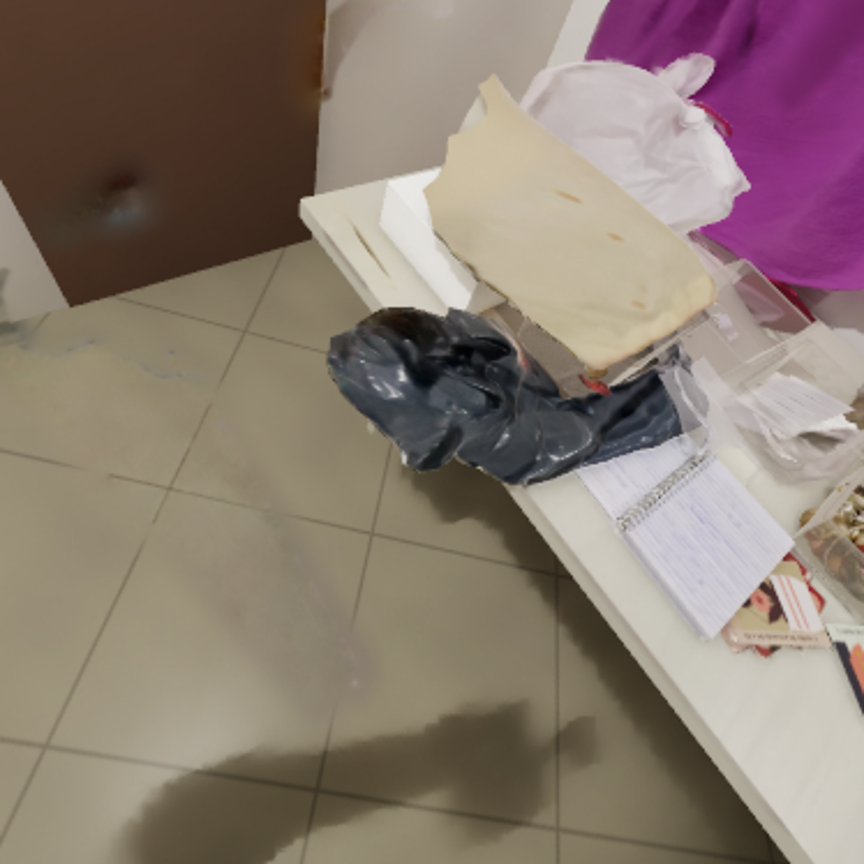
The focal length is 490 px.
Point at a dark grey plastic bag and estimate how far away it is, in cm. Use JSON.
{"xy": [470, 414], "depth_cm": 37.5}
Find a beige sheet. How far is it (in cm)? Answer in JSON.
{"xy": [601, 255], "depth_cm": 37.7}
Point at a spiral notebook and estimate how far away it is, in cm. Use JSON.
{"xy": [687, 548], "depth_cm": 42.4}
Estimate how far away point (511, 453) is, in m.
0.407
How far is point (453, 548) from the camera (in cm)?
114.5
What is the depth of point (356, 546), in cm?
109.6
